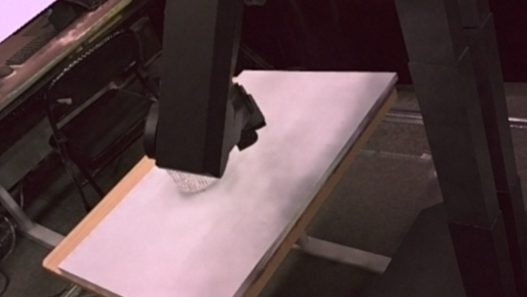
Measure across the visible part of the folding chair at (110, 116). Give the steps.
Real size ≈ 49.1 cm
Edge pixels: (52, 149), (156, 92)
Size in pixels = sqrt((156 - 52)^2 + (149 - 92)^2) = 119 px
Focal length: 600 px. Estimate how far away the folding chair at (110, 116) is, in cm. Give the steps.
Distance = focal length * real size / size in pixels = 600 * 49.1 / 119 = 247.6 cm
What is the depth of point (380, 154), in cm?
224.2
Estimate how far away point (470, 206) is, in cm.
104.1
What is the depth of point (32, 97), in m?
2.089
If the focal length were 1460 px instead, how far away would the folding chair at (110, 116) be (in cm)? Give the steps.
Distance = focal length * real size / size in pixels = 1460 * 49.1 / 119 = 602.4 cm
